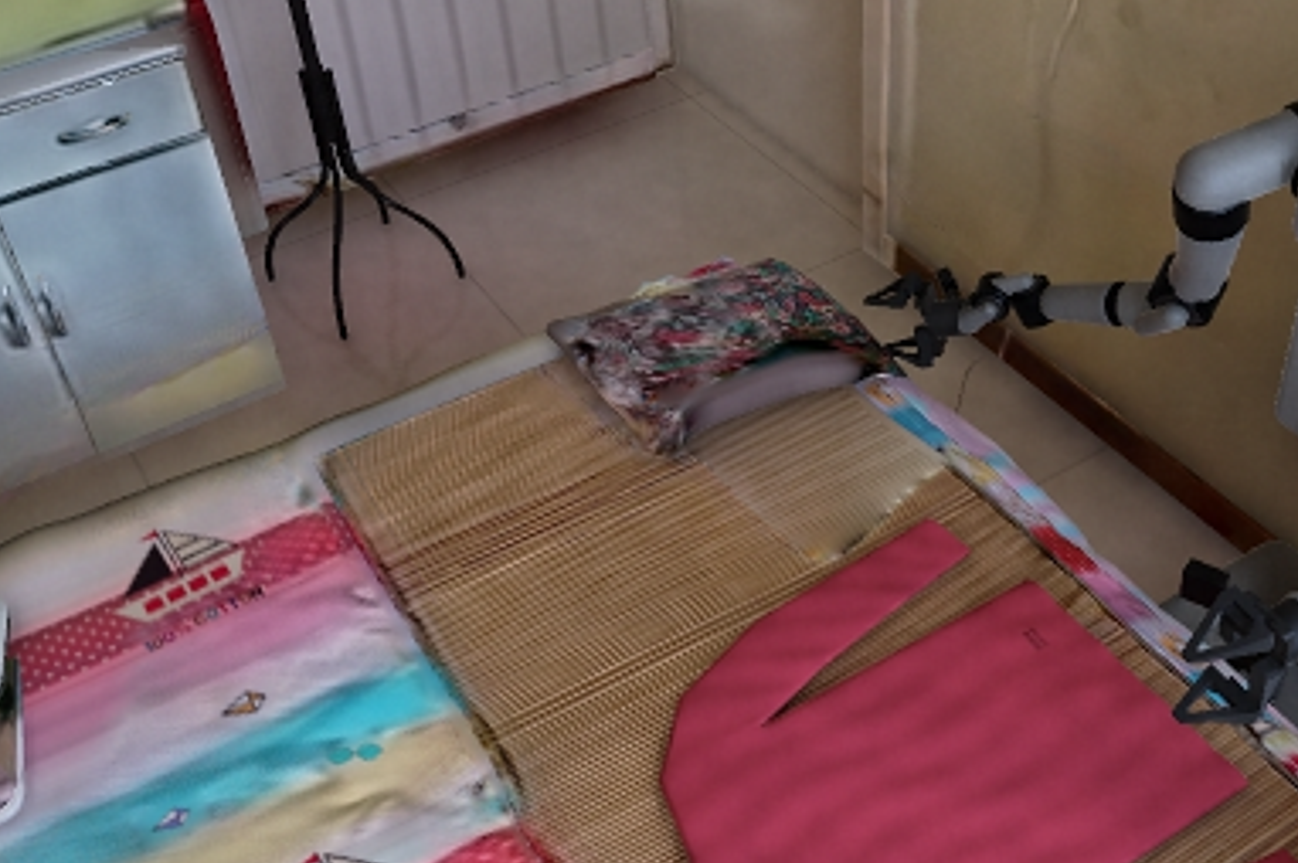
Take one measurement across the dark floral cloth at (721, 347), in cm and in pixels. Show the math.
Actual size ≈ 41.4 cm
Edges: (595, 390), (842, 306)
Size in the image = sqrt((842 - 595)^2 + (390 - 306)^2) = 261 px
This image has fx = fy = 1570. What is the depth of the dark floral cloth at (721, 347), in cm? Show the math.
Distance from the camera = focal length * actual size / size in the image = 1570 * 41.4 / 261 = 249.0 cm
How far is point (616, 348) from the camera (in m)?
2.329
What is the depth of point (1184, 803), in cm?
173.8
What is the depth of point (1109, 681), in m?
1.873
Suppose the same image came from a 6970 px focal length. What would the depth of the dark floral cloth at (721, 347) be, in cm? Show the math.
Distance from the camera = focal length * actual size / size in the image = 6970 * 41.4 / 261 = 1105.6 cm
